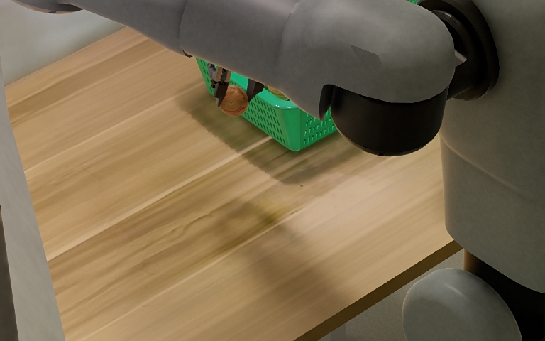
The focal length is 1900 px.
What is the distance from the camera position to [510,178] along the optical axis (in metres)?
1.79

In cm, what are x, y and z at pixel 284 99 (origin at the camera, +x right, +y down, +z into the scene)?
(1.7, -9.5, 253.2)

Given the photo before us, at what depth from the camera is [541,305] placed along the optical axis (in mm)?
1937

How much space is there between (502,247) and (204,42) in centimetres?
39.4

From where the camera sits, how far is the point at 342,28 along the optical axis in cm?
163.1

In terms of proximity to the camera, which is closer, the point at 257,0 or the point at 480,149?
the point at 257,0

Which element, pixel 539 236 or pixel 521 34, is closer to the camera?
pixel 521 34

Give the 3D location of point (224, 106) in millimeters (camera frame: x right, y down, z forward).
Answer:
(-58, -76, 2293)

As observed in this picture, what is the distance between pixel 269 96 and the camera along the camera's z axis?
2381 mm

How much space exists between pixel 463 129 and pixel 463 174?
90 mm

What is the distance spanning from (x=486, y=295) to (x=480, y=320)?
0.093 feet

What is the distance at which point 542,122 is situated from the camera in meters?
1.71

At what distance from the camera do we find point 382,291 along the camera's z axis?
7.422 ft

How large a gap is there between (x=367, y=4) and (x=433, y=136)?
0.14m

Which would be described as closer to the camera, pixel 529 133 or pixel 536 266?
pixel 529 133

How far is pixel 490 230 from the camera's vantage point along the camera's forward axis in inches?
74.22

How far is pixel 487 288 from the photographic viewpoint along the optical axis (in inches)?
75.74
